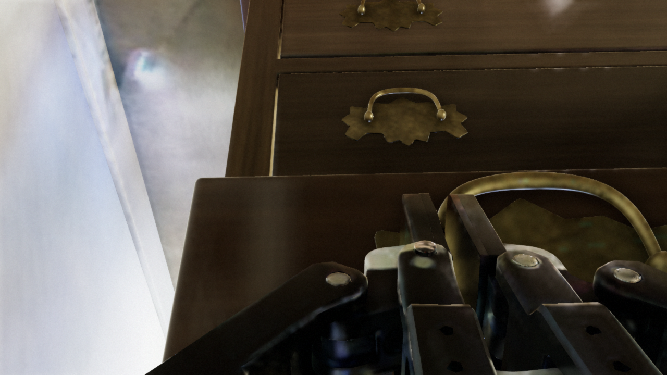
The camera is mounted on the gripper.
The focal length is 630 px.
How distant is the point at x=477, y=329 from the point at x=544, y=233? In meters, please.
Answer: 0.095m or so.
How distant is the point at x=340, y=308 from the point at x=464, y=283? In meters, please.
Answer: 0.045m or so.
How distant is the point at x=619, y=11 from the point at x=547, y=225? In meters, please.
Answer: 0.543m or so.
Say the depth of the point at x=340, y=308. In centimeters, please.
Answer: Looks like 11.6cm.
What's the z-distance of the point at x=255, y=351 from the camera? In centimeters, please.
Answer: Roughly 10.1cm from the viewpoint.
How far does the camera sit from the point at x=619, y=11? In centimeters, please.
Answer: About 64.1cm from the camera.
